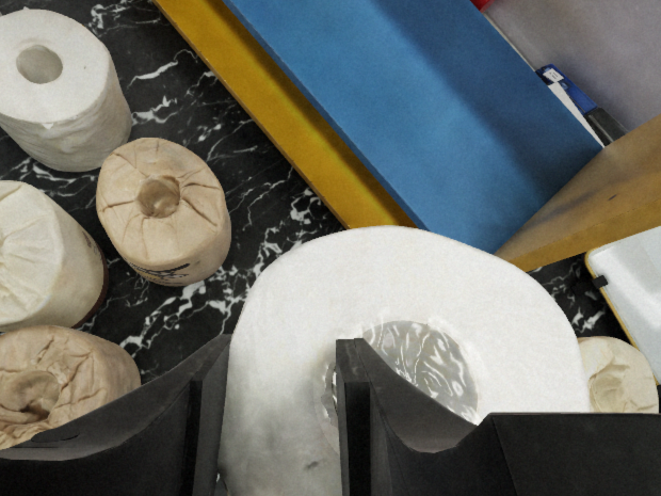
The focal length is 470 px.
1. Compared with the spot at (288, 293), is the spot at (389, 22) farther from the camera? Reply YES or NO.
YES
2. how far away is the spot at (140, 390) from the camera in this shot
The spot at (140, 390) sits about 94 millimeters away.
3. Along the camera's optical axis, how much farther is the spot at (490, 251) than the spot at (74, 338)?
Around 53 millimeters, I think.
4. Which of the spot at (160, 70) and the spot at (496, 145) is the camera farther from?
The spot at (160, 70), it's more distant.
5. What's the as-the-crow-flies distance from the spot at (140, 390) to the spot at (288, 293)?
Around 55 millimeters, point to point.
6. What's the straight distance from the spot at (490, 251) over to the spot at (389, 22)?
Estimated: 228 millimeters.
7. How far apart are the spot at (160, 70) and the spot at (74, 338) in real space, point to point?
Around 326 millimeters.
